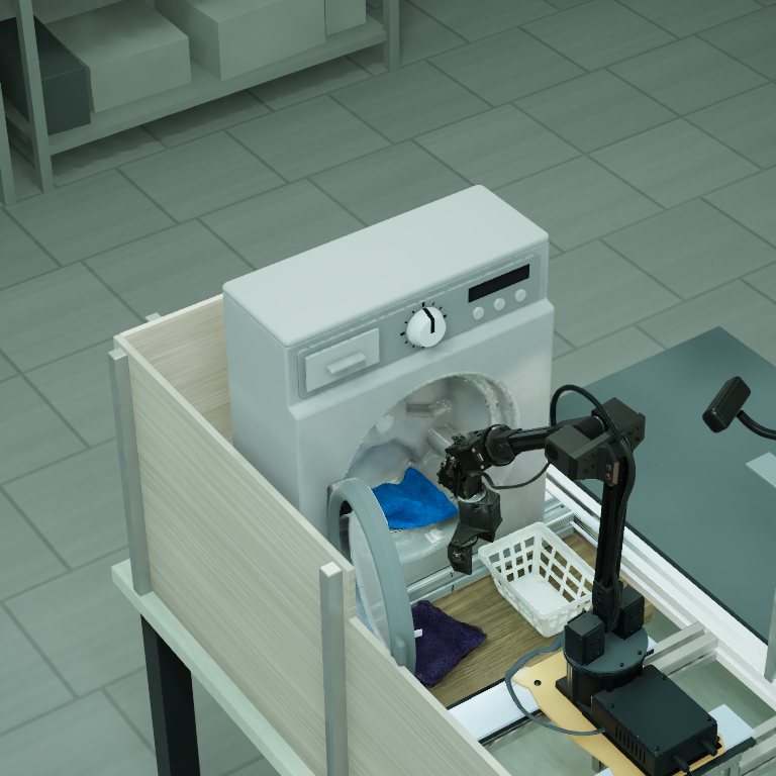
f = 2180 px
Quick check: width of the washing machine dial located at (427, 324)? I need it in m.
0.05 m

